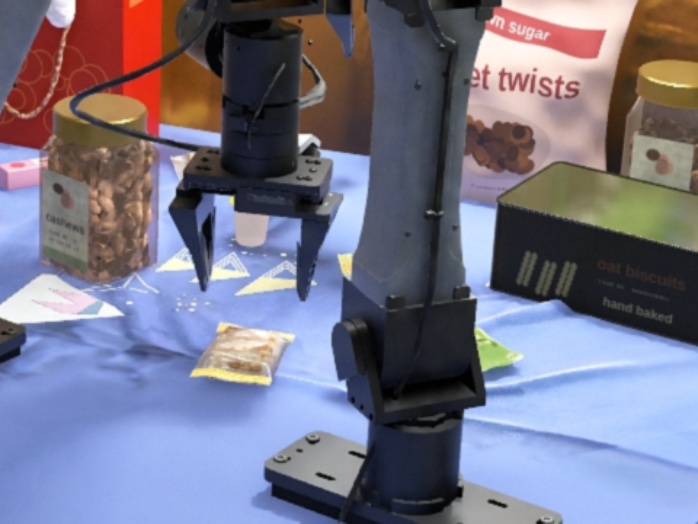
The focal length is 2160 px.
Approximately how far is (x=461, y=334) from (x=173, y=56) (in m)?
0.293

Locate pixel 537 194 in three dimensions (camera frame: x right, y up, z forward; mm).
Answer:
(162, 58, 1865)

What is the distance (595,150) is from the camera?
1.970 m

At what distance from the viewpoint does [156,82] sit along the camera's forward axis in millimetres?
2091

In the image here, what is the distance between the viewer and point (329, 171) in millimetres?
1601

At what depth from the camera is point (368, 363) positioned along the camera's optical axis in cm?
138.1

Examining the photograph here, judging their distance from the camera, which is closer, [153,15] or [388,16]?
[388,16]

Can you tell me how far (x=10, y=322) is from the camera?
1.652 metres

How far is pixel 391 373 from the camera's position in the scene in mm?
1384

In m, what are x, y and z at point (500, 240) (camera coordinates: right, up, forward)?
(0.126, 0.018, 1.797)

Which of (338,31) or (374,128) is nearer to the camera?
(374,128)

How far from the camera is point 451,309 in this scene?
1.384 m

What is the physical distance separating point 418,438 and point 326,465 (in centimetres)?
9.9

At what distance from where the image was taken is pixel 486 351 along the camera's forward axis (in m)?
1.666

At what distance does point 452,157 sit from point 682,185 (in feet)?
1.932

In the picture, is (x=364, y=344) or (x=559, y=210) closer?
(x=364, y=344)

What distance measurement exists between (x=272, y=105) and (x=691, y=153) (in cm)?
47.7

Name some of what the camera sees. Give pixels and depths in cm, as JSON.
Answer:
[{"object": "pink box", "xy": [9, 179], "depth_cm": 196.6}, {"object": "cashew jar", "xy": [119, 230], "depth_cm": 176.7}, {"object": "snack packet", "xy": [239, 344], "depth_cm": 164.8}, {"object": "black tin box", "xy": [659, 280], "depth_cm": 173.2}]
